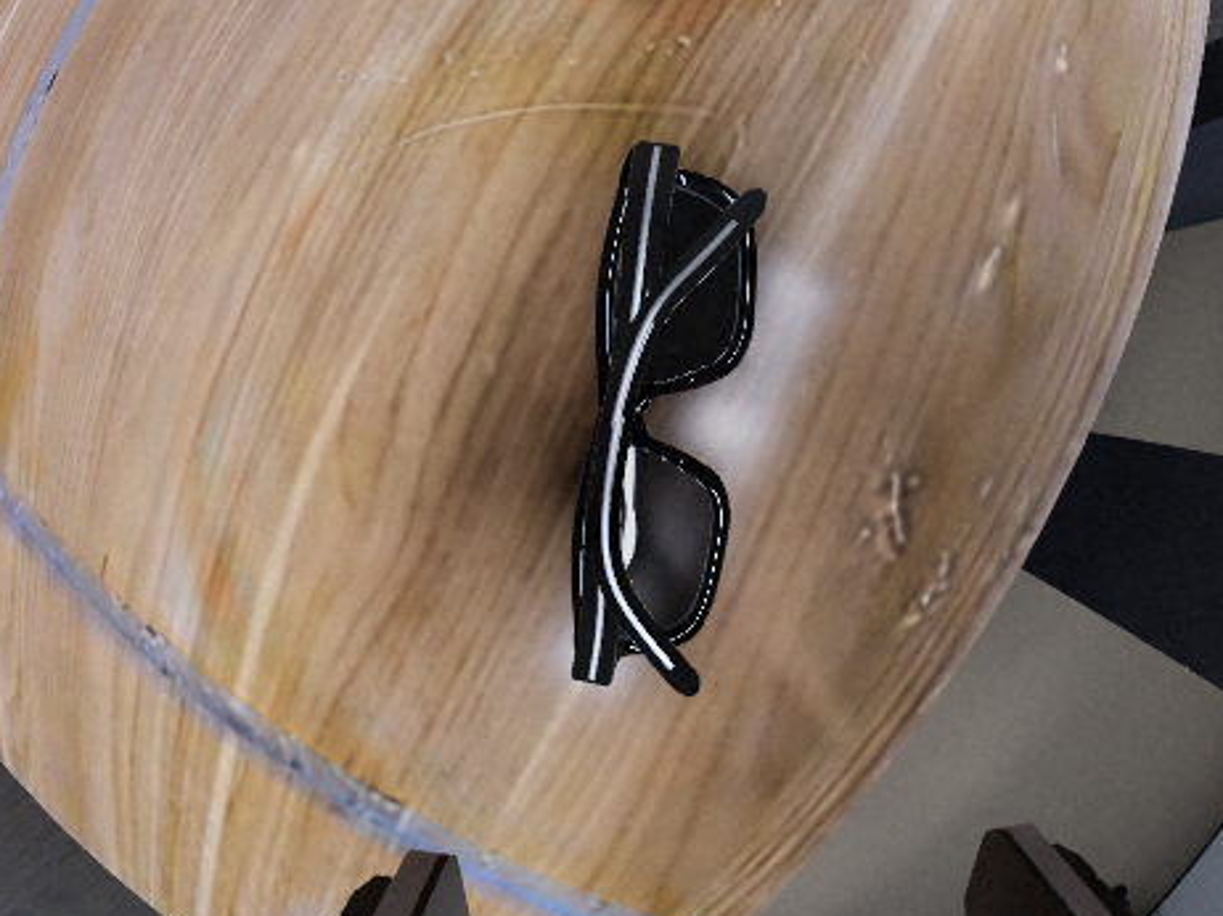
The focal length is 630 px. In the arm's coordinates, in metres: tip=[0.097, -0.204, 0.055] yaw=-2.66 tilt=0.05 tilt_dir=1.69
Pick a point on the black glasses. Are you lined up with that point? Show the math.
Black glasses: pixel (649, 546)
Going straight down, the gripper lands at: (699, 643)
Gap right in the image ≈ -0.015 m
Gap up in the image ≈ 0.032 m
Image right, in the arm's axes = (cos(yaw), sin(yaw)) = (cos(-2.66), sin(-2.66)) = (-0.886, -0.463)
Image up, in the arm's axes = (-sin(yaw), cos(yaw)) = (0.463, -0.886)
Move = gap right × image right + gap up × image up = -0.015 × (-0.886, -0.463) + 0.032 × (0.463, -0.886) = (0.028, -0.021) m
Goal = tip + move = (0.097, -0.204) + (0.028, -0.021) = (0.125, -0.225) m
Distance to move = √(0.028² + (-0.021)²) = 0.035 m
Lined up (within 0.02 m)? 0.035 ≥ 0.02, so no
